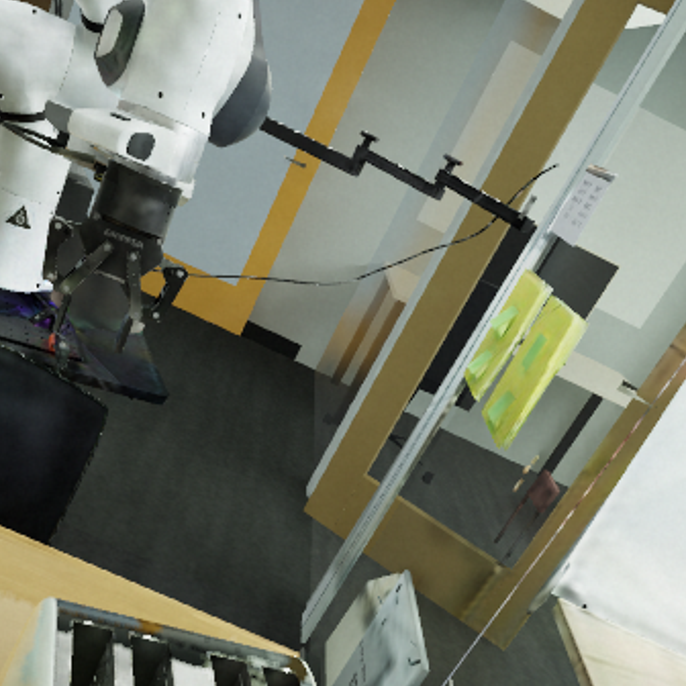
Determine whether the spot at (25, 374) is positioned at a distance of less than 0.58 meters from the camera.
No.
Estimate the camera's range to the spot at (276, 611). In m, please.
2.577 meters.
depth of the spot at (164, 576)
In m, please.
2.456 meters.
